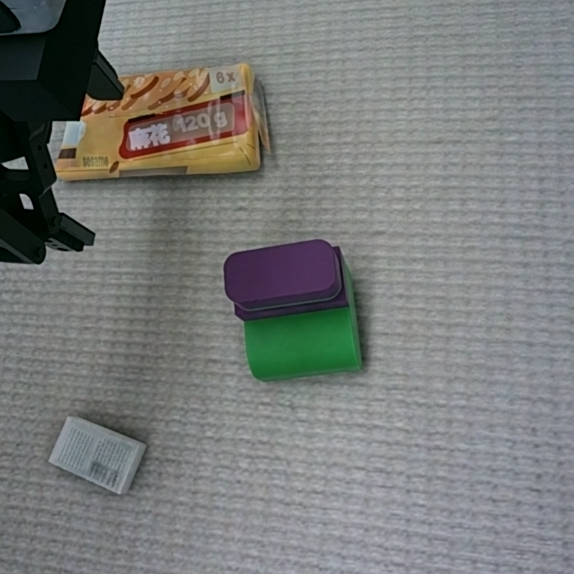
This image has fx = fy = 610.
**Question:** I'd like the distance from the camera to the green block seen at (304, 347). [centimetres] No need to be exact.
**Answer:** 35

**Question:** If I'm looking through this camera, how far away is the purple block seen at (252, 271)? [centimetres] No need to be exact.
**Answer:** 32

**Question:** How far is the surface at (116, 365) from where the picture was taken? [centimetres] No need to be exact.
**Answer:** 41

**Question:** Estimate the distance from the camera to the small white box seen at (101, 444). [centimetres] No need to be exact.
**Answer:** 39

**Question:** If you measured straight from the small white box seen at (101, 444) to the purple block seen at (252, 271) with a ruler, what would you get? [centimetres] No need to be exact.
**Answer:** 16

**Question:** What distance is there between the green block seen at (304, 347) and the yellow food box seen at (172, 126)? [centimetres] No need to be exact.
**Answer:** 18

**Question:** For this image, determine the depth of the surface at (296, 458). [centimetres] No need to be exact.
**Answer:** 37

